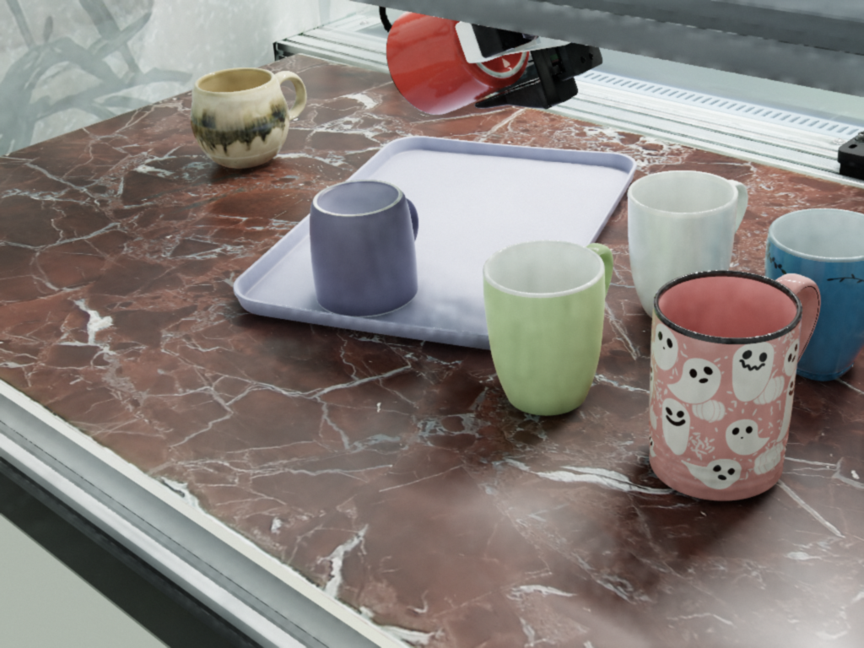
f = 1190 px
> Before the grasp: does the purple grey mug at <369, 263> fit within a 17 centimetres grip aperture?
Yes.
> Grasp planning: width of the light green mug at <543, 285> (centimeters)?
7.8
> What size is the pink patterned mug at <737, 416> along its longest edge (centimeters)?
14.3
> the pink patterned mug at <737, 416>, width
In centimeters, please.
8.5
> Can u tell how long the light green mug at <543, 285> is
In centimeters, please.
12.3
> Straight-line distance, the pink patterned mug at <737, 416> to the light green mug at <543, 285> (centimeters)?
19.9
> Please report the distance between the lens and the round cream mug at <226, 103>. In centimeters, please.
120.8
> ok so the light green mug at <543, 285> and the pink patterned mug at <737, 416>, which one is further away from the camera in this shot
light green mug
